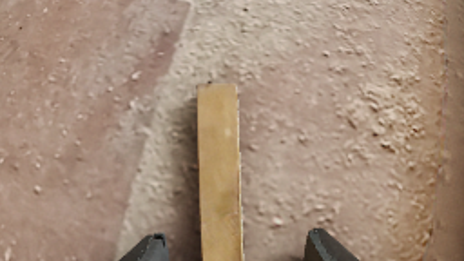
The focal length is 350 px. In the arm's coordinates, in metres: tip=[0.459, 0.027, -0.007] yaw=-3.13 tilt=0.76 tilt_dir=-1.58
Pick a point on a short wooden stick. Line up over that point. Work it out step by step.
Short wooden stick: pixel (225, 202)
Spot straight below the gripper: (235, 249)
Offset right in the picture: about -0.003 m
Offset up in the picture: about 0.014 m
Picture right, in the arm's axes = (cos(yaw), sin(yaw)) = (cos(-3.13), sin(-3.13)) = (-1.000, -0.012)
Picture up, in the arm's axes = (-sin(yaw), cos(yaw)) = (0.012, -1.000)
Move = offset right * picture right + offset up * picture up = -0.003 * (-1.000, -0.012) + 0.014 * (0.012, -1.000) = (0.003, -0.014) m
Target = tip + move = (0.459, 0.027) + (0.003, -0.014) = (0.462, 0.013) m
Length of the move = sqrt(0.003^2 + (-0.014)^2) = 0.014 m
Already lined up (within 0.02 m)? 0.014 < 0.02, so yes
